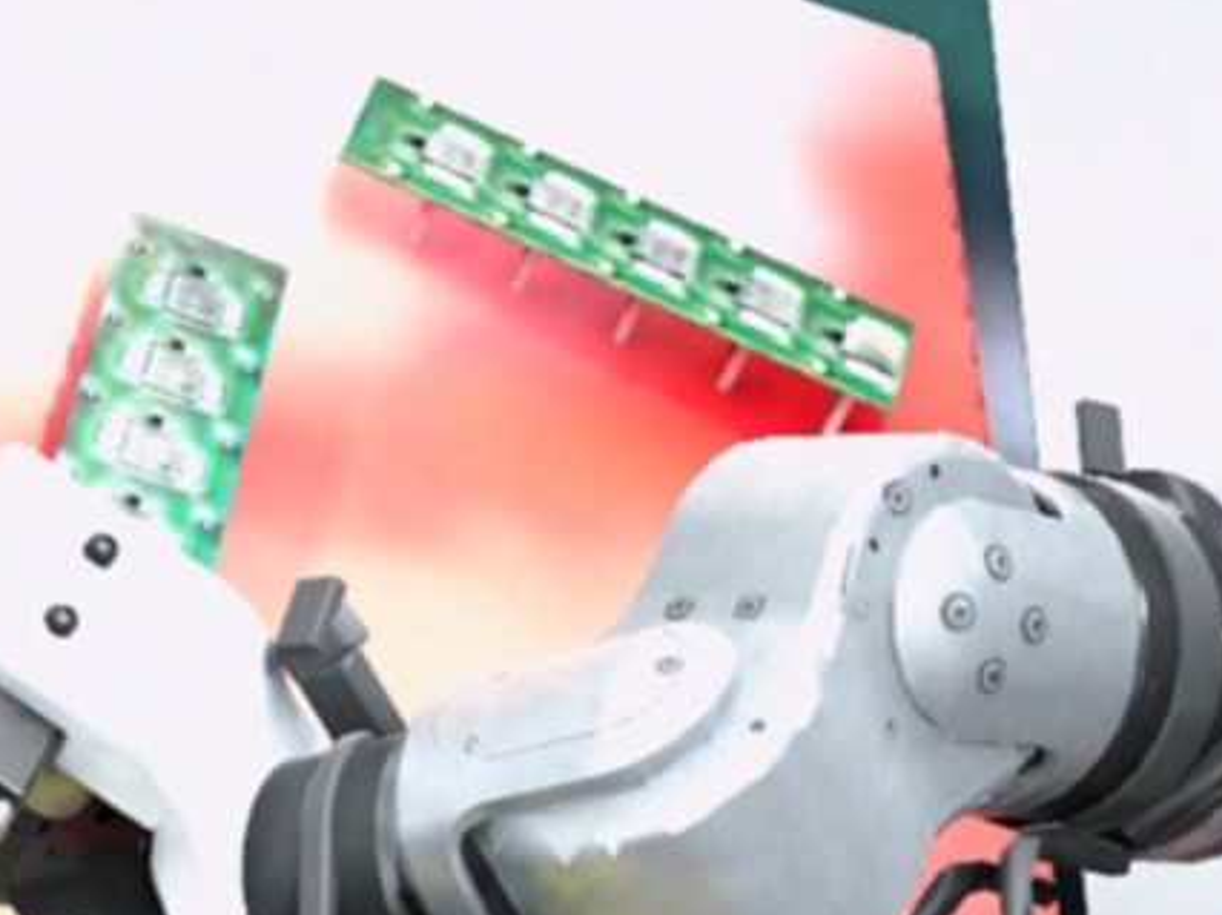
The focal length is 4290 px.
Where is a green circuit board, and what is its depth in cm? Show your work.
Position in the image: (787, 325)
Opposite edges: (347, 139), (897, 394)
Span in pixels = sqrt((897 - 347)**2 + (394 - 139)**2) = 606 px
Actual span ~ 15.5 cm
Depth = focal length * actual span / span in pixels = 4290 * 15.5 / 606 = 109.7 cm
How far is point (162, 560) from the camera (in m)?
0.71
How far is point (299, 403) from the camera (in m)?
1.05
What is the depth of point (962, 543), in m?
0.69
